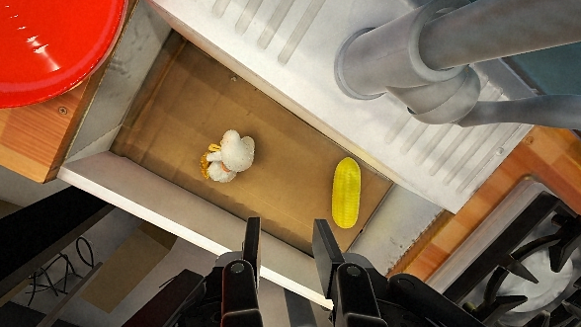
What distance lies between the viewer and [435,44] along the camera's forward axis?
10.5 cm

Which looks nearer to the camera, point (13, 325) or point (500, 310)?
point (500, 310)

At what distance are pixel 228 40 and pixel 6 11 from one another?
0.453ft

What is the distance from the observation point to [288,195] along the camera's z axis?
292 millimetres

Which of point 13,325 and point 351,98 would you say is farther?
point 13,325

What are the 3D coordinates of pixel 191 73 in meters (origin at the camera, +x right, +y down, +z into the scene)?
(-0.114, -0.100, 0.245)

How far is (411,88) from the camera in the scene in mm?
137

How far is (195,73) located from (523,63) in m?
0.263

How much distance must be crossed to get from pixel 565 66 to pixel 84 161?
1.109 feet

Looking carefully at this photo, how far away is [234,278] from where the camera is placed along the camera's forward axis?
0.264 feet

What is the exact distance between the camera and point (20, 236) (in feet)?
0.921

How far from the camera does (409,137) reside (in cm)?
20.8

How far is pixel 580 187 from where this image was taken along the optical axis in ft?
0.833

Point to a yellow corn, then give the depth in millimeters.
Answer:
(343,197), 279 millimeters

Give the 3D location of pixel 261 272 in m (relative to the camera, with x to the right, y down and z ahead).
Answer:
(-0.033, 0.112, 0.227)

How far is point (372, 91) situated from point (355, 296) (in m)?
0.130

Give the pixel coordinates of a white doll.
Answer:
(229, 158)

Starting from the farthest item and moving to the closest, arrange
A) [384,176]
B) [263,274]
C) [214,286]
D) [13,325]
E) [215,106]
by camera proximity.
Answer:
[13,325], [384,176], [215,106], [263,274], [214,286]

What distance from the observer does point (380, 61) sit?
0.131m

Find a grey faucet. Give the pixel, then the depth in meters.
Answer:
(509, 29), 0.079 meters
